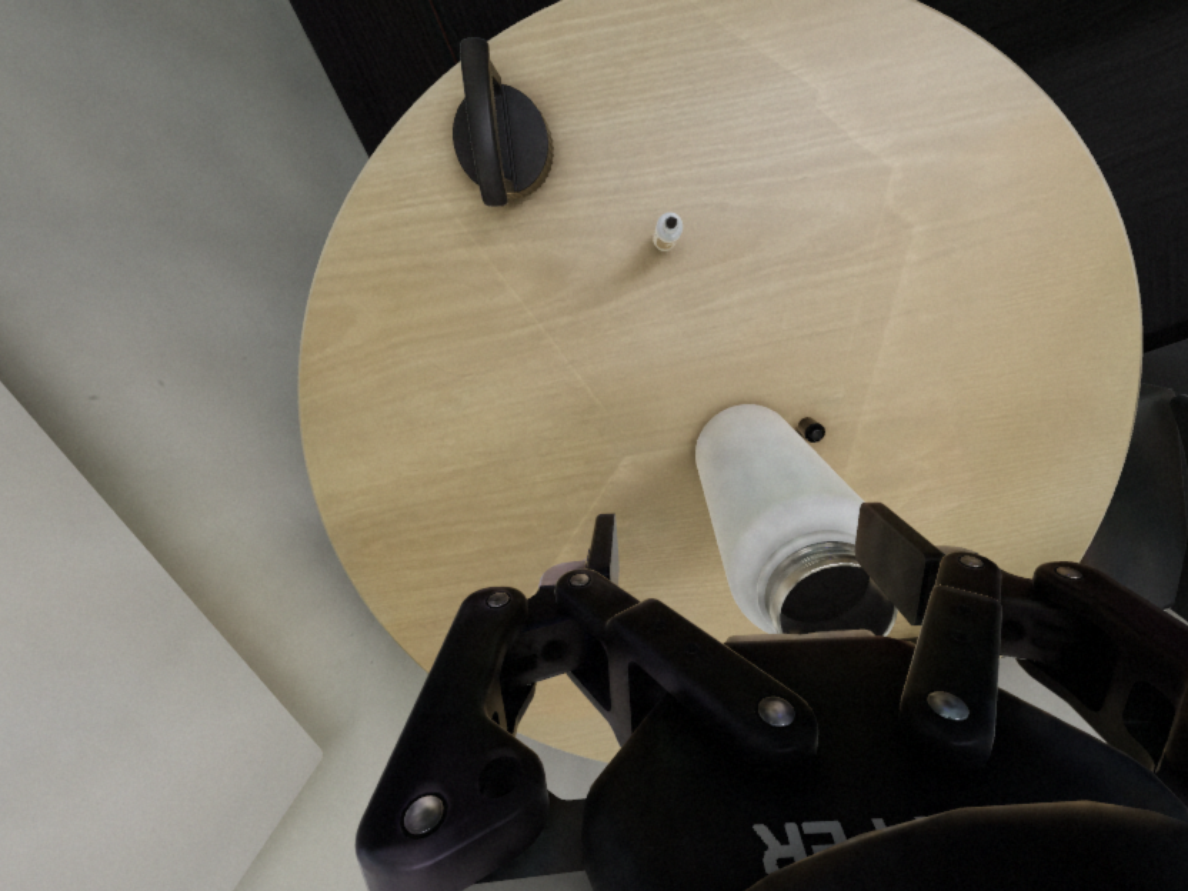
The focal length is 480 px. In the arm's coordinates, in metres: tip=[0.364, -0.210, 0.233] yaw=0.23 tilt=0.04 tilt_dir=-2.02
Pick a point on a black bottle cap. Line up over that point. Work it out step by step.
Black bottle cap: at (491, 146)
Where the gripper would land: (682, 378)
Error right in the image ≈ -0.124 m
Error up in the image ≈ 0.166 m
Image right, in the arm's axes = (cos(yaw), sin(yaw)) = (cos(0.23), sin(0.23)) = (0.974, 0.228)
Image up, in the arm's axes = (-sin(yaw), cos(yaw)) = (-0.228, 0.974)
Move = error right · image right + error up · image up = -0.124 · (0.974, 0.228) + 0.166 · (-0.228, 0.974) = (-0.159, 0.133) m
Goal = tip + move = (0.364, -0.210) + (-0.159, 0.133) = (0.205, -0.077) m
Distance to move = √((-0.159)² + 0.133²) = 0.207 m
Already lined up (within 0.02 m)? 0.207 ≥ 0.02, so no
